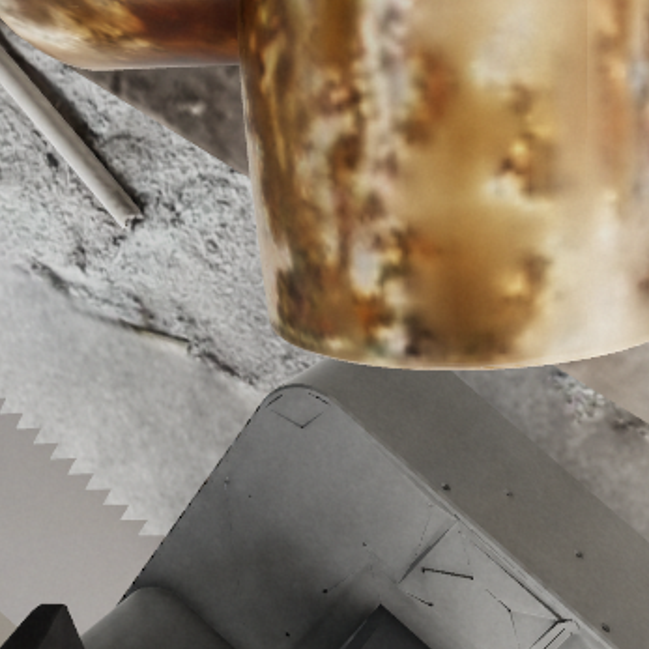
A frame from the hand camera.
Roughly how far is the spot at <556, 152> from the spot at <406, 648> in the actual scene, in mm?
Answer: Approx. 748 mm
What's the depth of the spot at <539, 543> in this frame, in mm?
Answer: Approx. 830 mm
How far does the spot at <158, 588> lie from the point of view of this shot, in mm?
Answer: Approx. 964 mm
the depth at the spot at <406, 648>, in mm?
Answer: Approx. 839 mm
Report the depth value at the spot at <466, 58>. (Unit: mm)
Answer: Approx. 150 mm
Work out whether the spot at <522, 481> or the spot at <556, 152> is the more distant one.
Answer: The spot at <522, 481>
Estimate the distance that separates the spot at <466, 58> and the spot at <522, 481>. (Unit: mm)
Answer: Approx. 781 mm
